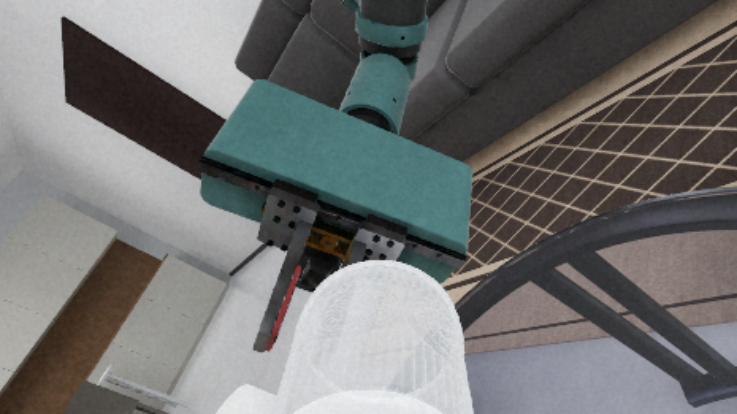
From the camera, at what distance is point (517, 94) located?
1.483 m

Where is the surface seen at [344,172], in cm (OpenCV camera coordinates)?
(-1.3, -1.9, 26.1)

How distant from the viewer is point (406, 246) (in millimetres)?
256

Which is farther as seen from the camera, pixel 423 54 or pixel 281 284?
pixel 423 54

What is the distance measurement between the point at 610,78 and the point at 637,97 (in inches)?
7.26

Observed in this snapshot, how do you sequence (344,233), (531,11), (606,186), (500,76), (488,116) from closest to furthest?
(344,233), (606,186), (531,11), (500,76), (488,116)

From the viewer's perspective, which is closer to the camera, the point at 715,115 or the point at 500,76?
the point at 715,115

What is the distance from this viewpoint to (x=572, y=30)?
1.255 meters

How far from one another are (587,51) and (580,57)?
26 mm

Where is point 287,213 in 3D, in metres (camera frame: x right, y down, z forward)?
(-0.042, 0.004, 0.242)

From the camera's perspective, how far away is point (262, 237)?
0.846ft

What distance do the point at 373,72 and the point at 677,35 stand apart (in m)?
1.269

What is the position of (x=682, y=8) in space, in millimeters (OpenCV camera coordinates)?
(779, -492, 1111)

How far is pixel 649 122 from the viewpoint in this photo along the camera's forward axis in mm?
1131

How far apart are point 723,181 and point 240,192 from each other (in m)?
0.979

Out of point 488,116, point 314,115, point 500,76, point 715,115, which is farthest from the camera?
point 488,116

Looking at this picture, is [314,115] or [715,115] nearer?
[314,115]

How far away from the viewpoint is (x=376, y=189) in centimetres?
26.0

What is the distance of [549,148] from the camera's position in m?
1.462

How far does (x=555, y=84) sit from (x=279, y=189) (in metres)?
1.374

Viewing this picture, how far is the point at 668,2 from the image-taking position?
111.2cm

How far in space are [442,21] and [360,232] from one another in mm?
1731

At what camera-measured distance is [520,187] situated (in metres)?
1.477
